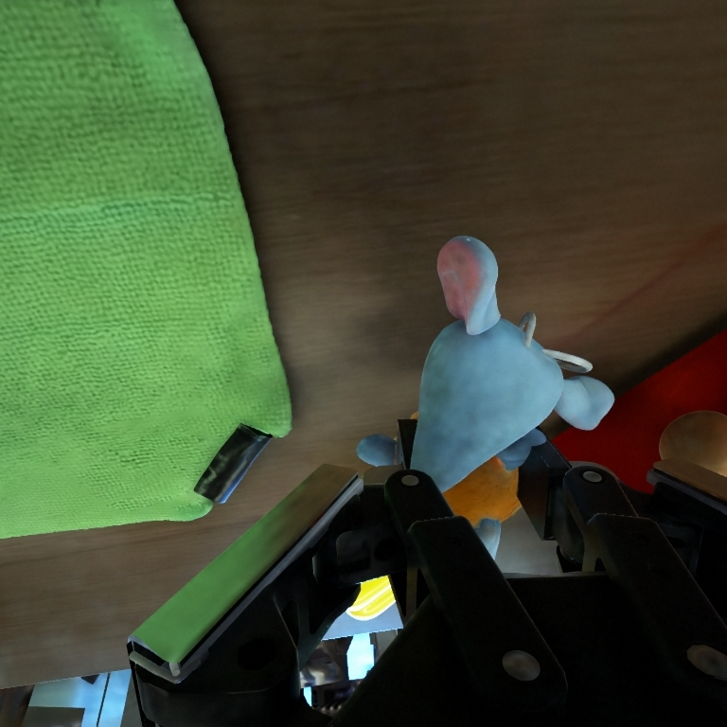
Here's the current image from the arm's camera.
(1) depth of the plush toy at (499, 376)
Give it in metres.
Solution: Roughly 0.131 metres from the viewpoint.
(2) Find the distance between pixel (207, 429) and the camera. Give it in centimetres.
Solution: Roughly 19.8 centimetres.
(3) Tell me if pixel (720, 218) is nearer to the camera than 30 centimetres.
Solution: yes
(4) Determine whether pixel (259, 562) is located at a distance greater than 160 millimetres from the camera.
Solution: no
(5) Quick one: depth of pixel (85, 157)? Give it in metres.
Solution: Pixel (85, 157) sits about 0.129 metres away.
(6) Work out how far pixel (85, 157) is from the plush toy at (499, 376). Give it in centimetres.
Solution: It comes to 11.7 centimetres.
